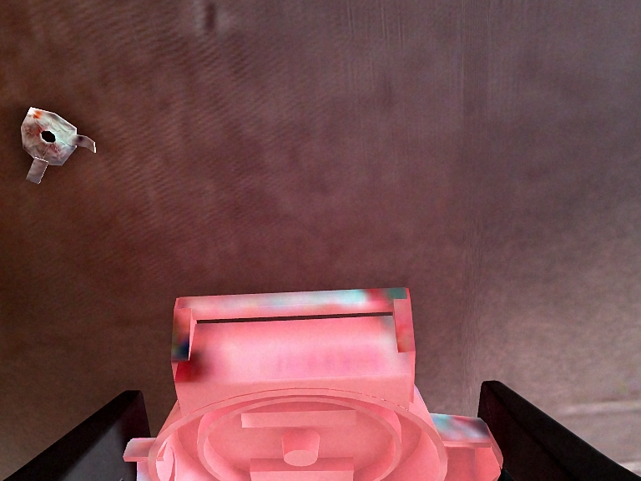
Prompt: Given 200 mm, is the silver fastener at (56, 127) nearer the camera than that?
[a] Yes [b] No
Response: a

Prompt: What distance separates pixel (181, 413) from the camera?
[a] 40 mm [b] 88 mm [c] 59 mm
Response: b

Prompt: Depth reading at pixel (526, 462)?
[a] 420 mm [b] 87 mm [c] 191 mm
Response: b

